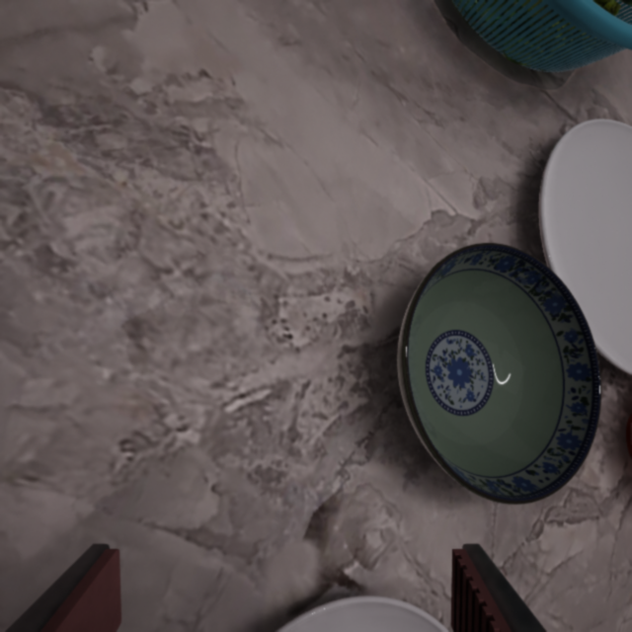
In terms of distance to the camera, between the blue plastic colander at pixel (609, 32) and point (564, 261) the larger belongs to point (564, 261).
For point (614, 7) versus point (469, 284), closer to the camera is point (469, 284).
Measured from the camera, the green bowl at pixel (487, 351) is 0.330 meters away.
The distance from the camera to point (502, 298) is 0.322 meters.
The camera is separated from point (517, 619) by 0.088 meters.
